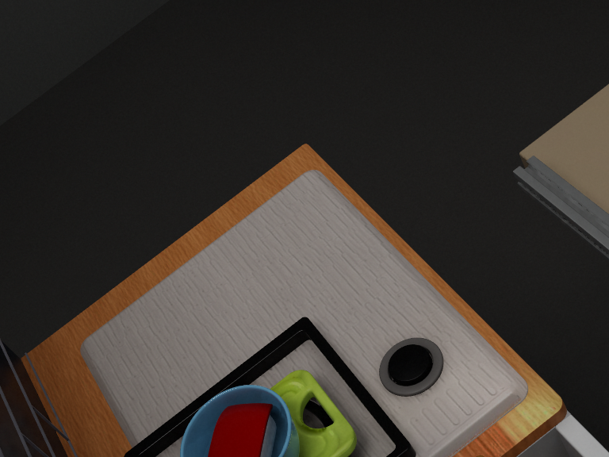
1. What's the z-distance of the knob at (405, 362) from the camera?
0.77 m
2. Estimate the distance between the camera and the surface at (396, 44).
2.19 m
3. is the surface at (557, 382) behind the surface at (604, 48) depth-wise
nope
4. Work out how far the surface at (90, 156) is from the knob at (405, 362).
1.67 m
5. How far is the surface at (71, 193) from me, looking through this camera?
2.31 m
6. How far does the surface at (90, 156) lie from the point of view of this shot?
2.36 m
7. Not the pixel distance, the real one: how far is the surface at (558, 15) from the surface at (396, 44)?
0.30 m
8. Guess how far the surface at (130, 226) is from the lens.
2.17 m
